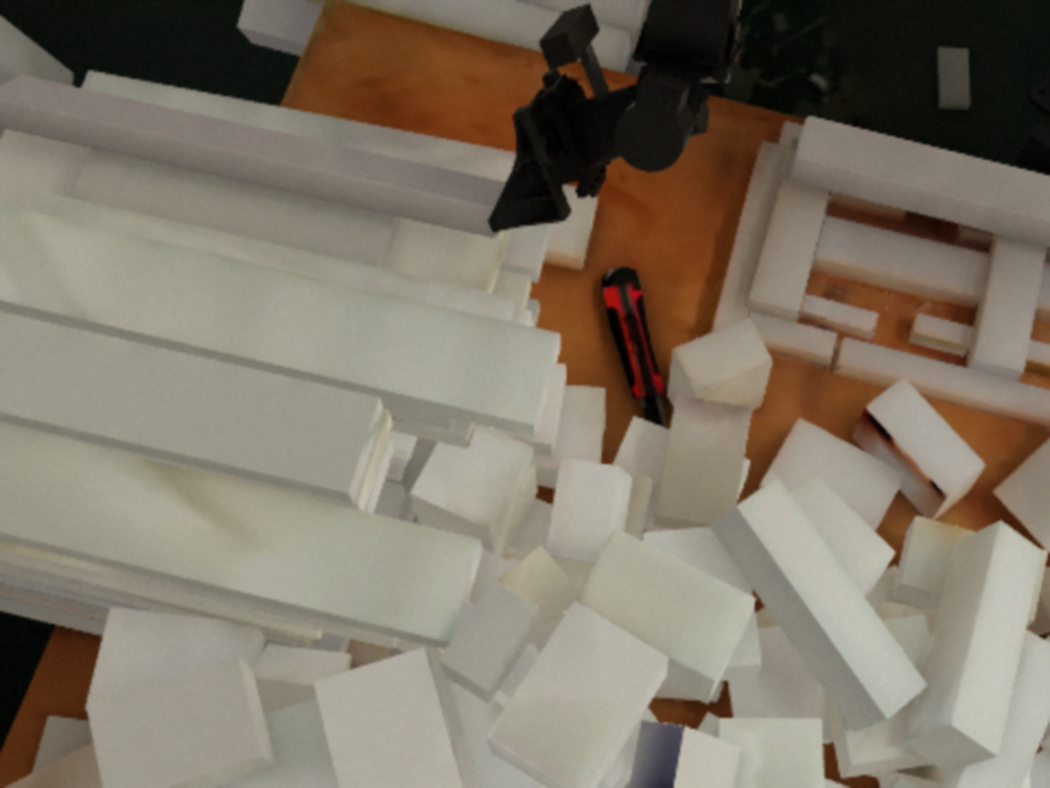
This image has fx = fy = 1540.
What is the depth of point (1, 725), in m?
2.023
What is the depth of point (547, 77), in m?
1.368
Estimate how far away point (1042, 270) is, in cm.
154.6
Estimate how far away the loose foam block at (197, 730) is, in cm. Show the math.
Actual size ≈ 11.4 cm
Endpoints: (98, 762), (262, 710)
Size in the image = sqrt((262 - 98)^2 + (762 - 710)^2) = 172 px
Depth = focal length * actual size / size in the image = 1540 * 11.4 / 172 = 102.1 cm
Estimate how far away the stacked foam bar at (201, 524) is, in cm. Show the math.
Actual size ≈ 8.4 cm
Endpoints: (186, 586), (213, 475)
Size in the image = sqrt((213 - 186)^2 + (586 - 475)^2) = 114 px
Depth = focal length * actual size / size in the image = 1540 * 8.4 / 114 = 113.5 cm
